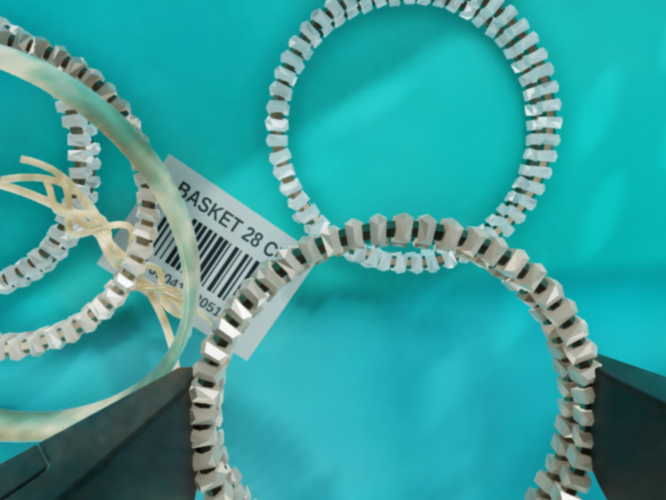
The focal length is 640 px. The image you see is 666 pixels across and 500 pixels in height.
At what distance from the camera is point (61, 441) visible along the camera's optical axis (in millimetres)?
75

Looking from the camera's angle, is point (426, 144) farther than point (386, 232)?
Yes

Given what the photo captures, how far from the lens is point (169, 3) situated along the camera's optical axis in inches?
5.64

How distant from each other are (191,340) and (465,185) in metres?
0.075

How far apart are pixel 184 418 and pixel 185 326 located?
0.122ft

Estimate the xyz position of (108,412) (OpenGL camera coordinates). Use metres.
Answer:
(-0.030, -0.021, -0.084)

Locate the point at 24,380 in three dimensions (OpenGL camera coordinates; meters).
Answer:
(-0.074, -0.031, -0.155)

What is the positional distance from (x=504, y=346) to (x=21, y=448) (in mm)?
121

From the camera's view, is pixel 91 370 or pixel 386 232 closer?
pixel 386 232

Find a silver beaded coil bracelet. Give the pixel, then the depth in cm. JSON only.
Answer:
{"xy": [563, 472], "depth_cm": 10.3}

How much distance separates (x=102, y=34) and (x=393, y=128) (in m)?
0.069

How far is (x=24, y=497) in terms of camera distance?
0.200 ft

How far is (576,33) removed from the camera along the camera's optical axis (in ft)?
0.483

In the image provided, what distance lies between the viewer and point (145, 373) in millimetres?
155

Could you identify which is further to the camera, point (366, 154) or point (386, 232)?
point (366, 154)

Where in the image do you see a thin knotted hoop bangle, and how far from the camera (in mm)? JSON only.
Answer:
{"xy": [100, 225], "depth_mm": 130}

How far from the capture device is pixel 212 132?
5.81 inches

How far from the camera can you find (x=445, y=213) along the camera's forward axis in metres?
0.152

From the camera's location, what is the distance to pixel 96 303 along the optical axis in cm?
12.6
